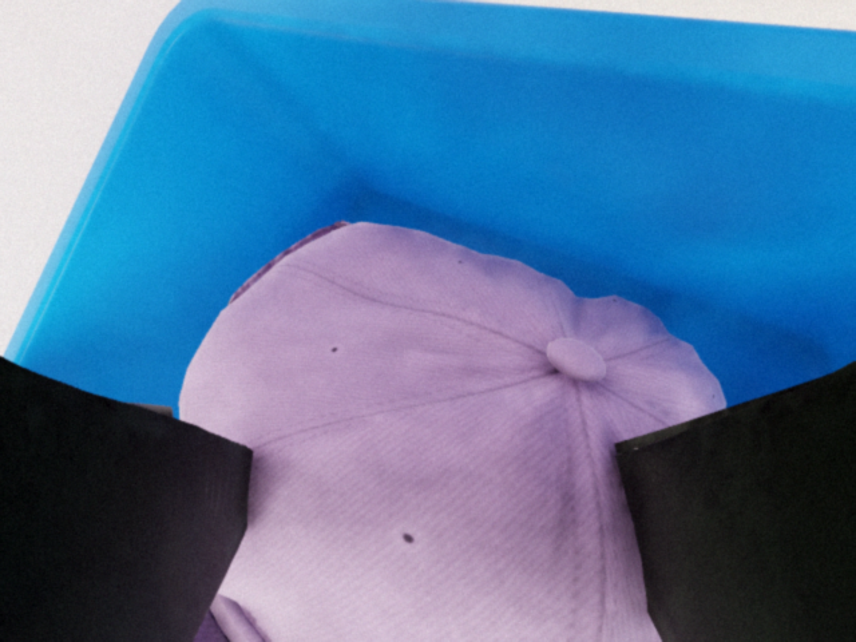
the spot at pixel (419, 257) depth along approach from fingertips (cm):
8
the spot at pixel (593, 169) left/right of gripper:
right
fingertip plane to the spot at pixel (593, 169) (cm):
8
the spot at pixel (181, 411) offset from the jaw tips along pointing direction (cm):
5
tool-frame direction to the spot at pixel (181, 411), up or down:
down
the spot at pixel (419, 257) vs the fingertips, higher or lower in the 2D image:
higher
